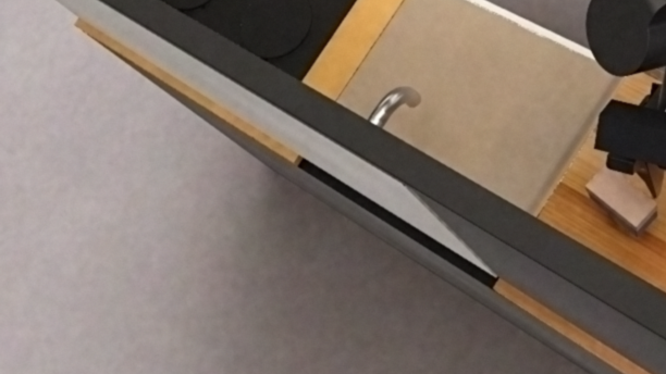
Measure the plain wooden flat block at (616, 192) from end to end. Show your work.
Physical span ≈ 6.1 cm
Opposite edges: (594, 175), (648, 218)
Span in the image = √((648 - 594)² + (218 - 175)²) = 69 px
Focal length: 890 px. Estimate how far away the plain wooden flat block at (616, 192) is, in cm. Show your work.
Depth = focal length × physical span / span in the image = 890 × 6.1 / 69 = 78.7 cm
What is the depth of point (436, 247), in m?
0.900
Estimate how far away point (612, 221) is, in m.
0.841
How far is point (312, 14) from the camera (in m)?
1.000
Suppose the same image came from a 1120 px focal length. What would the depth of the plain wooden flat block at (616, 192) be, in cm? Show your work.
Depth = focal length × physical span / span in the image = 1120 × 6.1 / 69 = 99.0 cm
